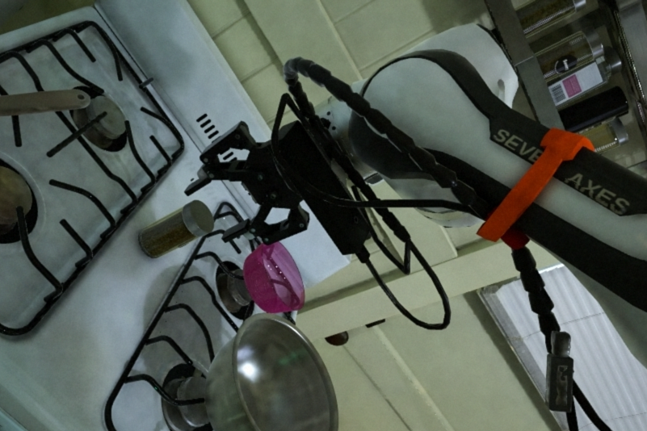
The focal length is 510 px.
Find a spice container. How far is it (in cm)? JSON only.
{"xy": [179, 235], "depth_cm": 60.7}
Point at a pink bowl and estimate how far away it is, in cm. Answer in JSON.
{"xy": [275, 264], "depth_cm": 82.9}
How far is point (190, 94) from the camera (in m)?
0.81
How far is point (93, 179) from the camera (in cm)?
65.0
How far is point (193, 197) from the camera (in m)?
0.78
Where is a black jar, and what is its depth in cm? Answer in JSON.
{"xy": [601, 109], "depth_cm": 70.0}
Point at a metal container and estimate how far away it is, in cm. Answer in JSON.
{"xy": [281, 420], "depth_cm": 64.7}
